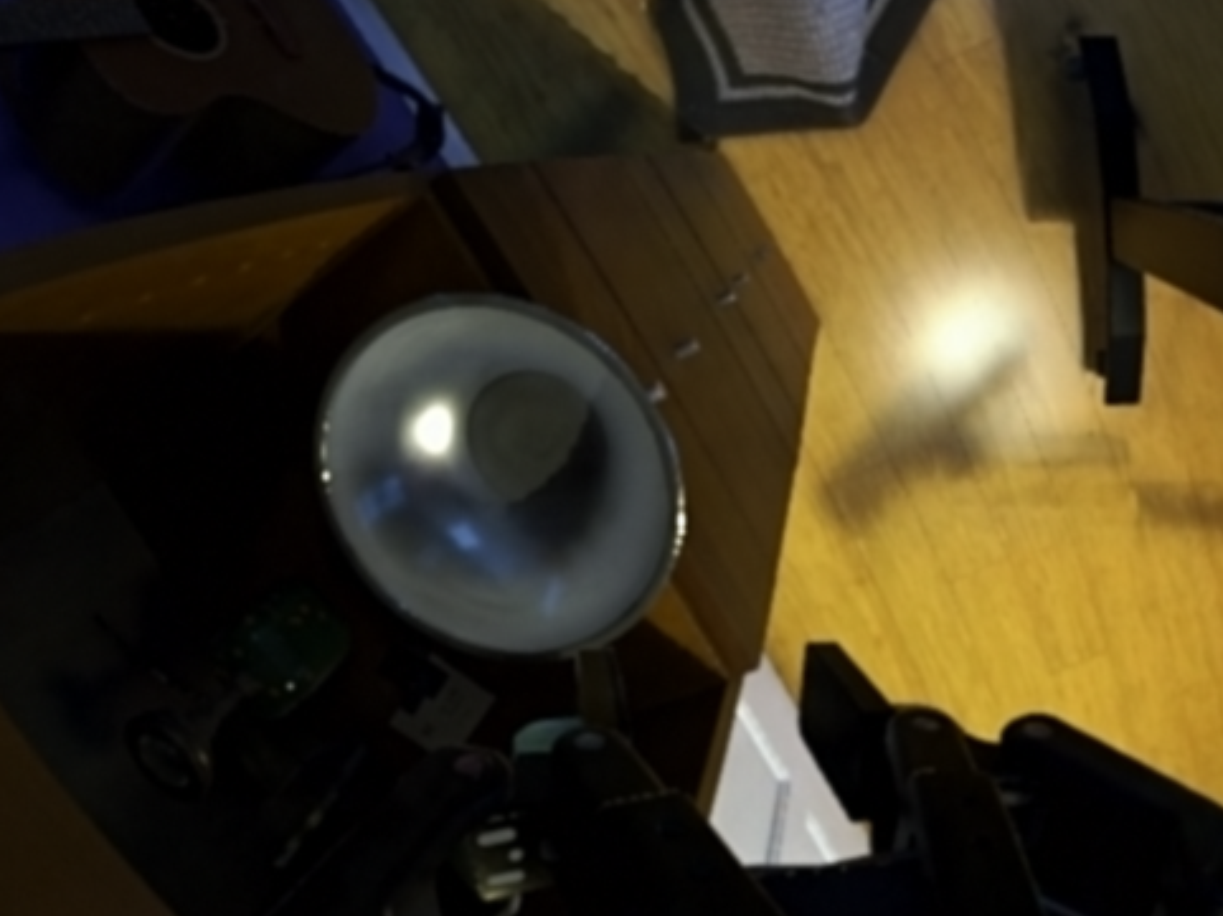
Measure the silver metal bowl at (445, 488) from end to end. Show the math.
True size ≈ 19.5 cm
Opposite edges: (357, 336), (639, 617)
Size in pixels = √((639 − 357)² + (617 − 336)²) = 398 px
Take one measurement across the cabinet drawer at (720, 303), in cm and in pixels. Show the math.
True size ≈ 34.9 cm
Opposite edges: (634, 155), (801, 443)
Size in pixels = √((801 − 634)² + (443 − 155)²) = 333 px
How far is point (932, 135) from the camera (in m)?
1.23
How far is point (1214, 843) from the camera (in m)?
0.08
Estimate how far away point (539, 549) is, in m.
0.49
